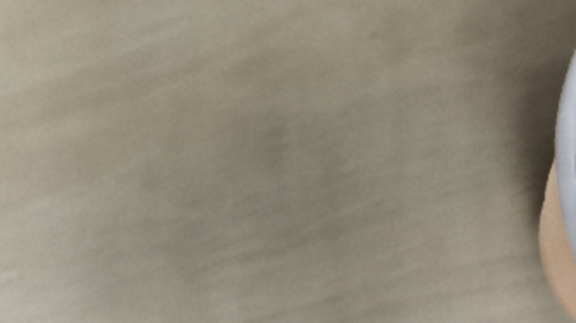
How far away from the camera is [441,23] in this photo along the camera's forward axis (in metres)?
0.336

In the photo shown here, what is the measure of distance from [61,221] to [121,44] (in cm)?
5.0

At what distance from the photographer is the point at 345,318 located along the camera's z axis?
1.063ft

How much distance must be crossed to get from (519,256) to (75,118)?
0.122 m

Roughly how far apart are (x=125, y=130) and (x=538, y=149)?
10.9 cm

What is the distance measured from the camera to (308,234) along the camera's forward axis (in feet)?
1.075

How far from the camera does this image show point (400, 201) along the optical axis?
1.078 ft

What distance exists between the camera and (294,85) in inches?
13.16

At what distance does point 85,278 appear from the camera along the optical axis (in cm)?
32.7

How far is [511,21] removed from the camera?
0.336 metres

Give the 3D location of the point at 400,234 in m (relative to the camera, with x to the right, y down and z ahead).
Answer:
(0.029, 0.019, 0.327)

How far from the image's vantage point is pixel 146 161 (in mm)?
332

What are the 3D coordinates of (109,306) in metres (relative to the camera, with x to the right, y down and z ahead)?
(-0.046, 0.037, 0.326)

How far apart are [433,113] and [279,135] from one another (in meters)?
0.041

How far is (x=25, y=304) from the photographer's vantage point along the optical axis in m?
0.326

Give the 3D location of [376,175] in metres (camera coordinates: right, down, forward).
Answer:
(0.023, 0.004, 0.330)

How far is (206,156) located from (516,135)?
0.082 meters

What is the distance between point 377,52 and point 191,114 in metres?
0.052
